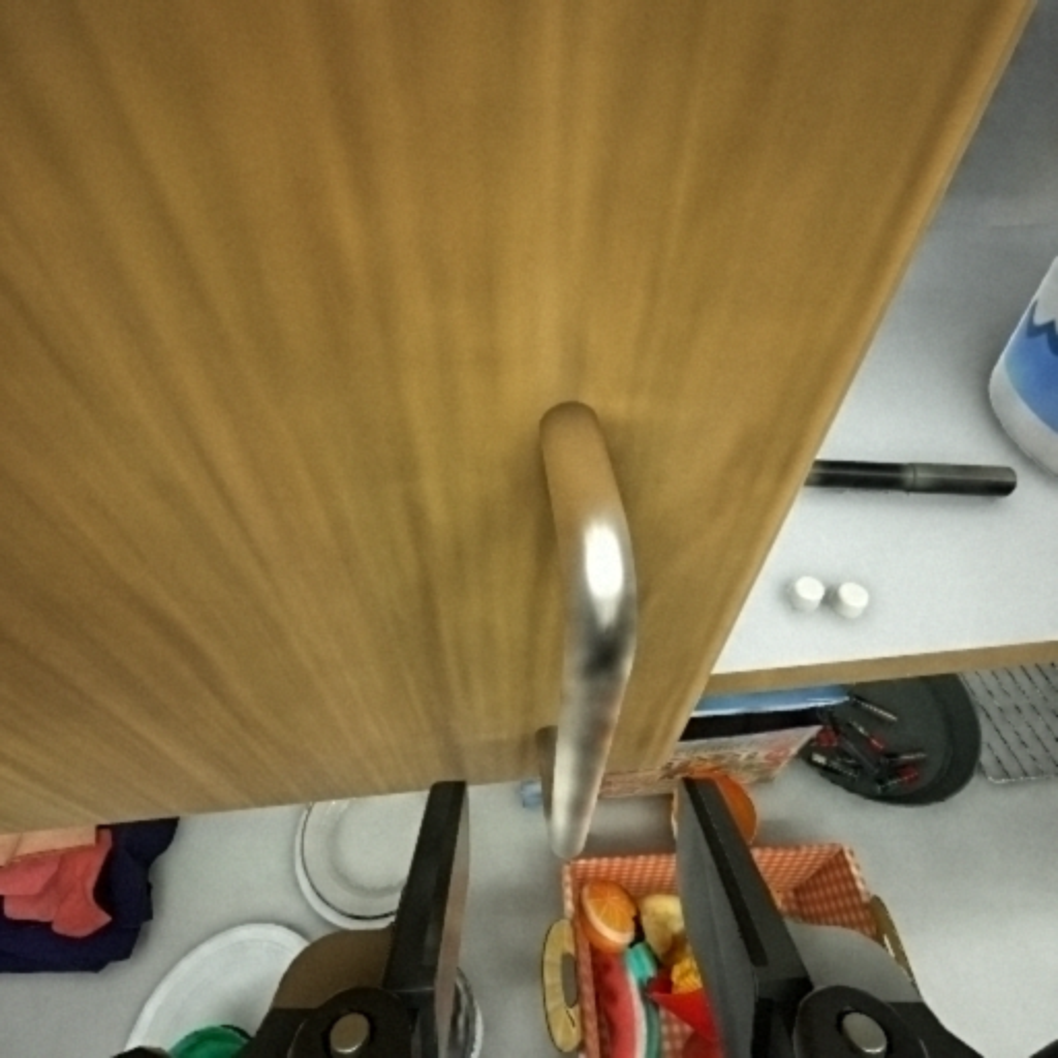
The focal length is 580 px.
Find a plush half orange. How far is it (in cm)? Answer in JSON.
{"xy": [600, 906], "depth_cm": 50.8}
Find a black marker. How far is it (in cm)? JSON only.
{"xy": [866, 472], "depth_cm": 23.1}
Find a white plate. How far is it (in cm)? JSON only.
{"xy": [308, 895], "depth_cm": 57.3}
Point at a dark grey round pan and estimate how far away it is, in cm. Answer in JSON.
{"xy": [926, 726], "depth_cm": 69.4}
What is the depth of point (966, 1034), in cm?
51.5
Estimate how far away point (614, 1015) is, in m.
0.486
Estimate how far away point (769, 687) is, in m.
0.198
